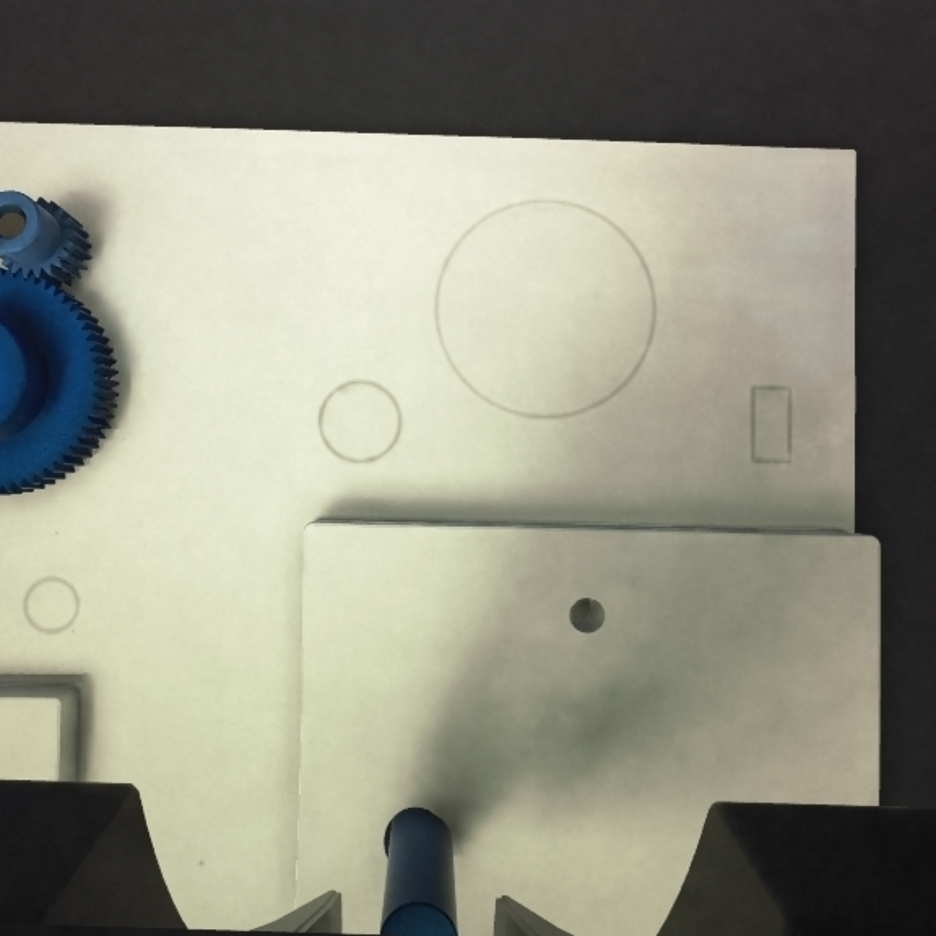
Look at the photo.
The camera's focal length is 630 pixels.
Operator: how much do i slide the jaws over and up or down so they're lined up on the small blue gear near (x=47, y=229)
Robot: left 9.7 cm, up 14.4 cm
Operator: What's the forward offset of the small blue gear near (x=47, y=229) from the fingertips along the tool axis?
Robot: 6.9 cm
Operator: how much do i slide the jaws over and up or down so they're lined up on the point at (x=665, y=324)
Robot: right 6.9 cm, up 11.9 cm
